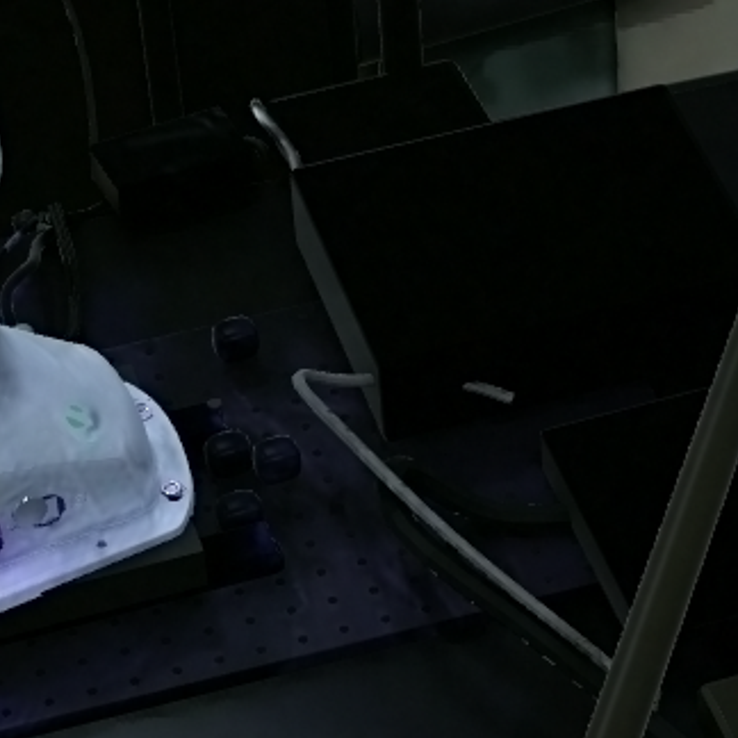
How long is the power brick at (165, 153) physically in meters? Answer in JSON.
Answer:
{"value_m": 0.10}
